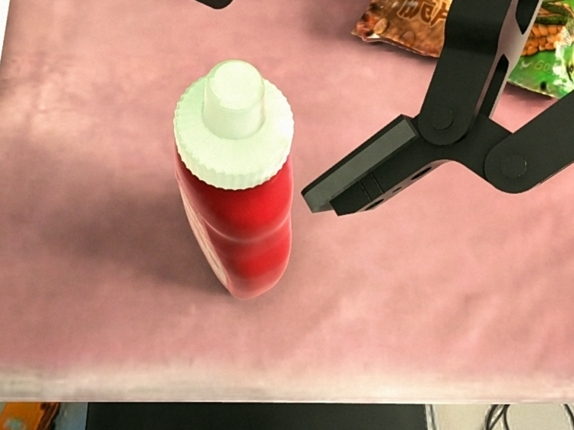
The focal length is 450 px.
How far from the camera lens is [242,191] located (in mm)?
156

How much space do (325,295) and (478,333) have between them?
10.2 cm

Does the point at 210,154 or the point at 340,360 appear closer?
the point at 210,154

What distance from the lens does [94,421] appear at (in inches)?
29.23

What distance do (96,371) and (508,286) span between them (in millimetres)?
264

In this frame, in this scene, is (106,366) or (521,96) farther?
(521,96)

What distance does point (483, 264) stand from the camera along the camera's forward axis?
0.31 meters

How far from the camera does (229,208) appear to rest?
0.526 ft

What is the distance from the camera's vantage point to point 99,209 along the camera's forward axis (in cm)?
28.9

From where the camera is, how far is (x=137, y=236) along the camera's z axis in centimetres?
28.7

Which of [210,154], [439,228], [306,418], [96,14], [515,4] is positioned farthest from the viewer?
[306,418]

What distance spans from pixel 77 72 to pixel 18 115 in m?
0.05

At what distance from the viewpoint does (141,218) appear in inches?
11.44

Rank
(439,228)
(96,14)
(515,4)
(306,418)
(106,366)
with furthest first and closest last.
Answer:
(306,418), (96,14), (439,228), (106,366), (515,4)

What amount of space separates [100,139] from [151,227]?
7.2 cm

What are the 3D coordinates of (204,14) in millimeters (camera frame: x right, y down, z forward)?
(-63, -153, 345)

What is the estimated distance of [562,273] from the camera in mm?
310

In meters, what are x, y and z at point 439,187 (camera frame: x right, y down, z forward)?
(0.107, -0.020, 0.320)

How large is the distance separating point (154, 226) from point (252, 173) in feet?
0.55

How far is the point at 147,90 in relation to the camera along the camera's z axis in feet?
1.05

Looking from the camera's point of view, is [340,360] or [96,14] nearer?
[340,360]

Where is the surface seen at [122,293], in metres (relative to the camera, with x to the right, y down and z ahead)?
(-0.100, 0.048, 0.275)

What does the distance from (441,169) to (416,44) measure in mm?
97
